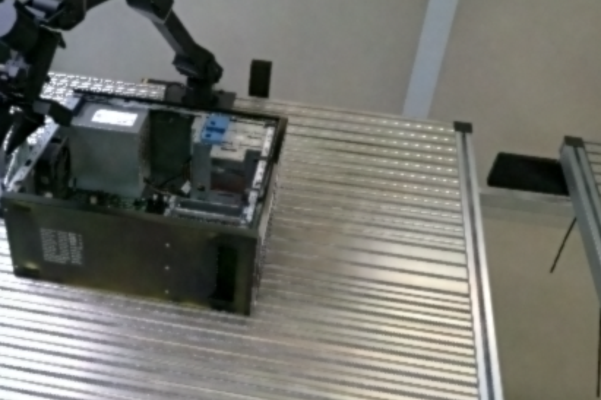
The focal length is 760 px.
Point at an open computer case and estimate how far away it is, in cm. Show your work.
Location: (117, 224)
Endpoints: (15, 173), (273, 218)
Size in the image = sqrt((273 - 15)^2 + (218 - 173)^2) = 262 px
True size: about 43.1 cm
Distance = focal length * true size / size in the image = 760 * 43.1 / 262 = 125.0 cm
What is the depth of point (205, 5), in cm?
246.0
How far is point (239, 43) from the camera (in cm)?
252.3
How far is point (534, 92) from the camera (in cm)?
243.7
